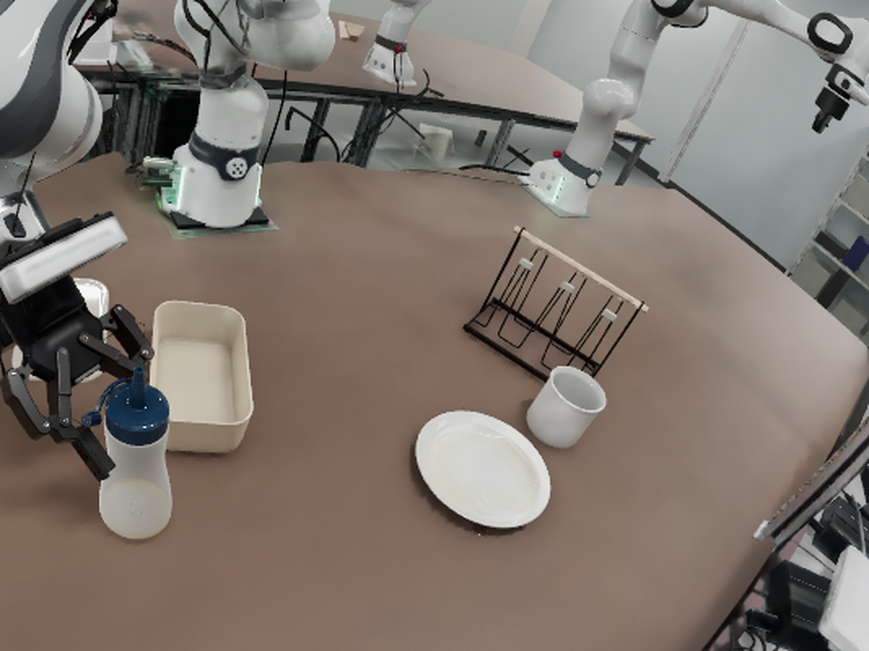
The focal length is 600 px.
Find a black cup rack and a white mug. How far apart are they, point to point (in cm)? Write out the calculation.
Black cup rack: at (547, 355), depth ~ 101.1 cm
White mug: at (560, 399), depth ~ 79.3 cm
Offset across the image ~ 4.8 cm
Depth offset = 101.1 - 79.3 = 21.8 cm
Distance = sqrt(offset across the image**2 + depth offset**2) = sqrt(4.8**2 + 21.8**2) = 22.3 cm
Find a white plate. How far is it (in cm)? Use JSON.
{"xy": [461, 451], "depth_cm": 75.5}
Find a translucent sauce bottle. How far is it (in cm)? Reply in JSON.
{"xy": [140, 485], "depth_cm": 46.6}
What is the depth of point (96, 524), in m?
0.500
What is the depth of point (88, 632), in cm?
41.3
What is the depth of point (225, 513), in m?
0.571
